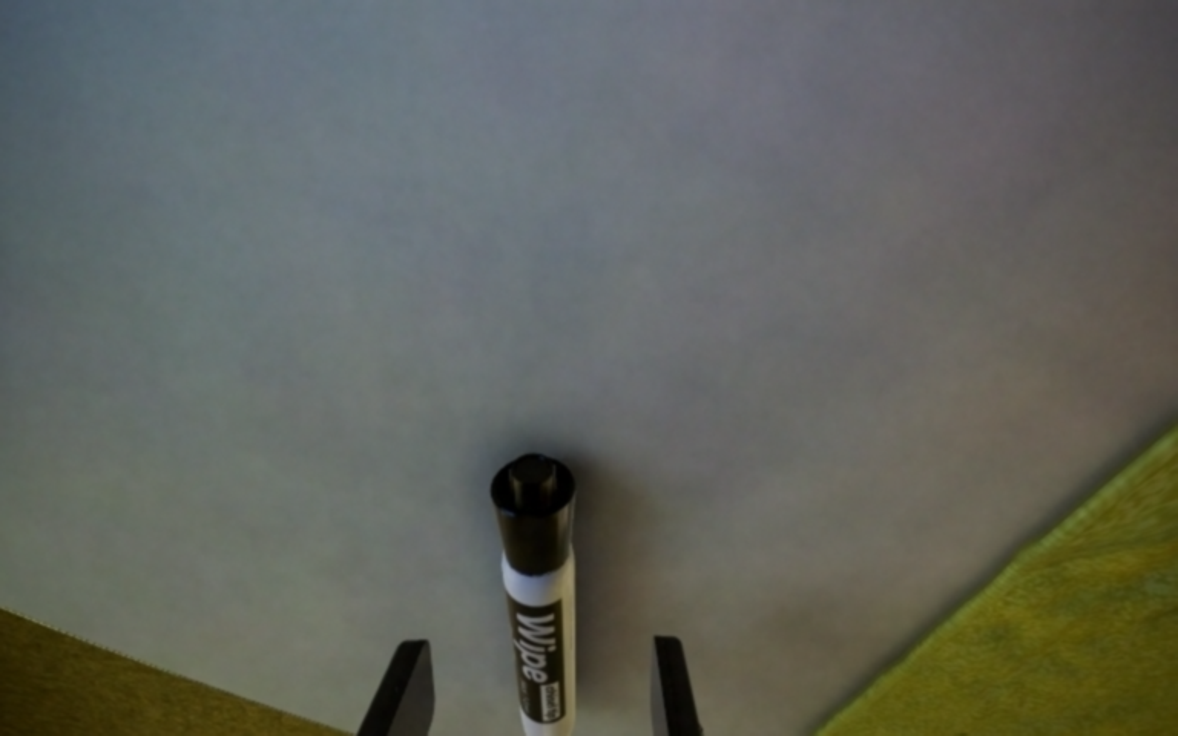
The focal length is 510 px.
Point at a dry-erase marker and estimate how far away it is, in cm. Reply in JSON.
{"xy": [545, 614], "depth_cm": 13.0}
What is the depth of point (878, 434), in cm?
12.3
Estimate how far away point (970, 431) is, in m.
0.12
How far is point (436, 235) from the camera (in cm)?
9.7
